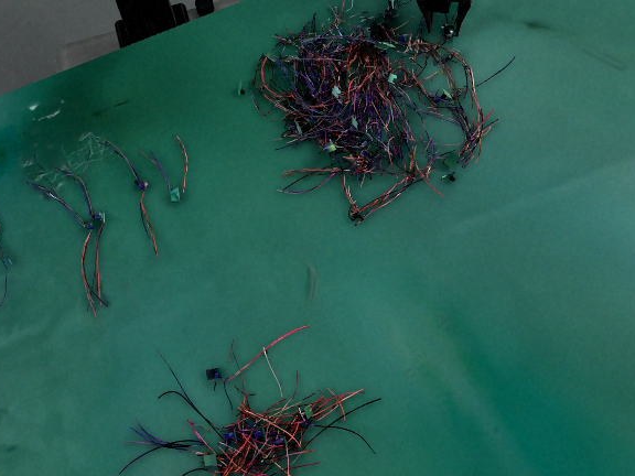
**Work out whether the spot at (353, 399) or the spot at (383, 36) is the more distant one.**
spot at (383, 36)

**Compare the depth of the spot at (502, 436) and the spot at (427, 127); which is closer to the camera?**
spot at (502, 436)

**How far away does the spot at (70, 257) sit from the point where this was shot (centimeters)?**
205

**Find the real distance, not the image one, between the spot at (502, 436) and the spot at (70, 257). Give it in centimeters.**
73

